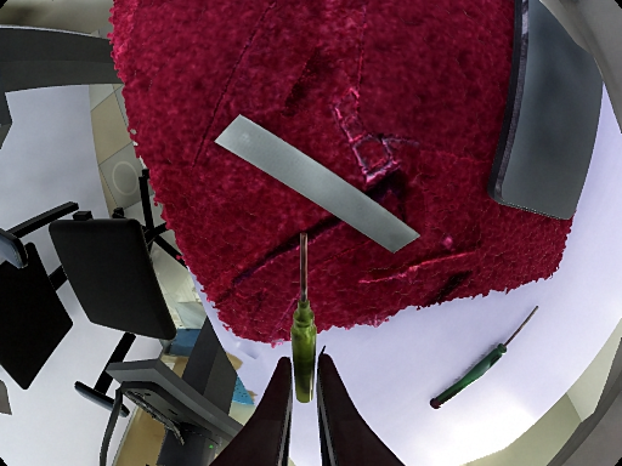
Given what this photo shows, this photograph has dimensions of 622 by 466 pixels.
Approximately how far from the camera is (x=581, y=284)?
0.152m

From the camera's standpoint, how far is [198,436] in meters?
0.208

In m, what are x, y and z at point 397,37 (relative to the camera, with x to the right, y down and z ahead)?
(0.036, -0.082, 0.085)

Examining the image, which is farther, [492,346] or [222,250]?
[492,346]

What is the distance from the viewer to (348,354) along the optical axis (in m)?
0.175

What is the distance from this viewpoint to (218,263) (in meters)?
0.135

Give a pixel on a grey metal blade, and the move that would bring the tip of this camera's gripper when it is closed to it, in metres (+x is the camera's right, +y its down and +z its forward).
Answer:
[310,172], offset (0.002, -0.076, 0.017)

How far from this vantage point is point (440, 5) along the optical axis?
7.5cm

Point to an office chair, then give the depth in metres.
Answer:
[84,251], 0.598 metres

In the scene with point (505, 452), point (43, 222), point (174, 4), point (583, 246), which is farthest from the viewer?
point (505, 452)

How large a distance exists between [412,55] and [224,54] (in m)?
0.079

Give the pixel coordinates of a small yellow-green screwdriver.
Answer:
(309, 334)

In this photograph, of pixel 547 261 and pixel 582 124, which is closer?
pixel 582 124

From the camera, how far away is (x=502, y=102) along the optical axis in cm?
9.2

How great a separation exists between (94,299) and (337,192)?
995 mm

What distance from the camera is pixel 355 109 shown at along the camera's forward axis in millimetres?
100

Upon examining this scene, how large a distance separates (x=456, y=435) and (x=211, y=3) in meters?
0.550

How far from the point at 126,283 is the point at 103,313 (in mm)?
258

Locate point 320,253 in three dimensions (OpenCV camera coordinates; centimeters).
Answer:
(0.5, 1.0, 13.1)

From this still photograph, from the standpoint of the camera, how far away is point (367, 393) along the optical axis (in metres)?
0.203
